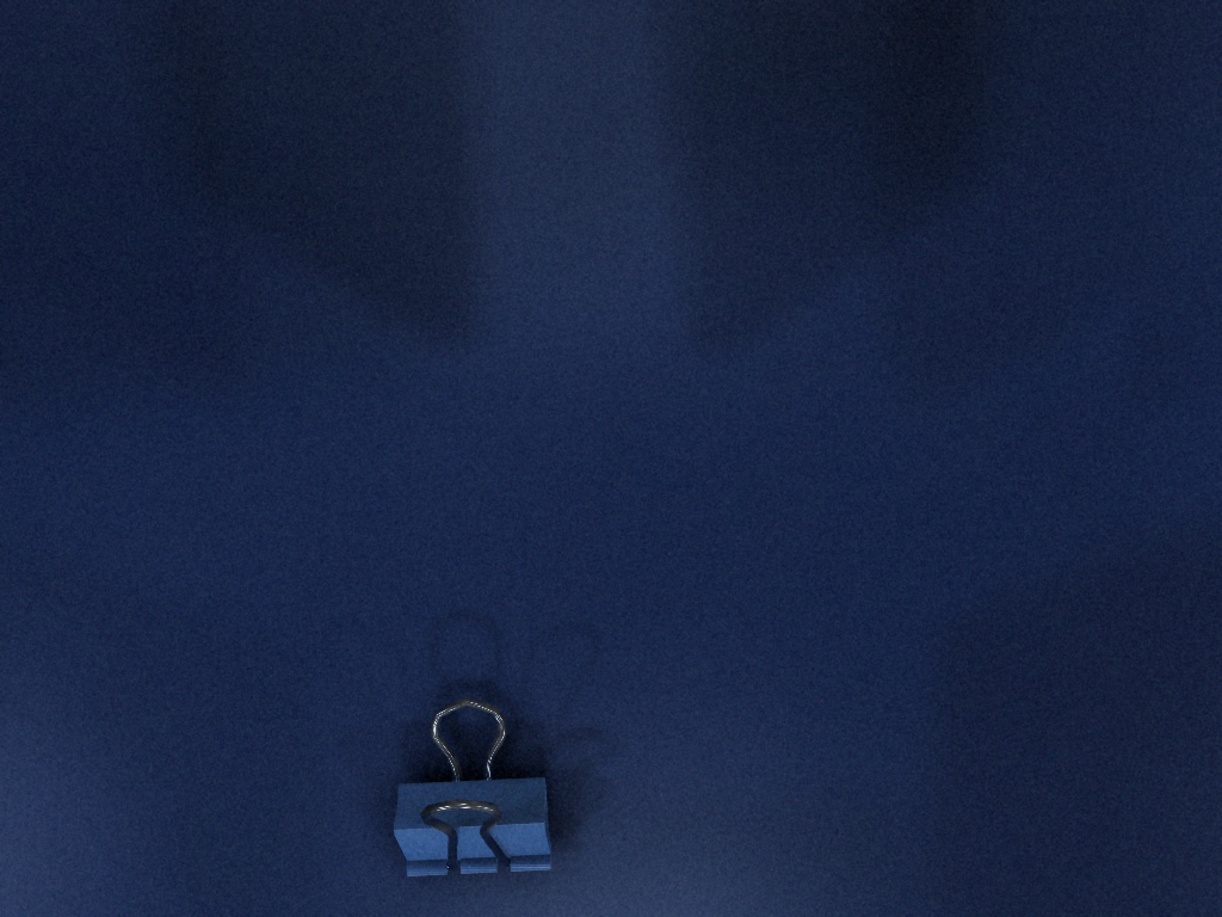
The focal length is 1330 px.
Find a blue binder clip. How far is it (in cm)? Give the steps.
Location: (421, 828)
Endpoints: (398, 788), (545, 782)
Size in the image = sqrt((545 - 398)^2 + (788 - 782)^2) = 147 px
Actual size ≈ 1.4 cm
Depth = focal length * actual size / size in the image = 1330 * 1.4 / 147 = 12.7 cm
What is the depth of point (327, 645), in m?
0.130
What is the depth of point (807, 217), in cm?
11.7
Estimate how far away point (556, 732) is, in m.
0.133
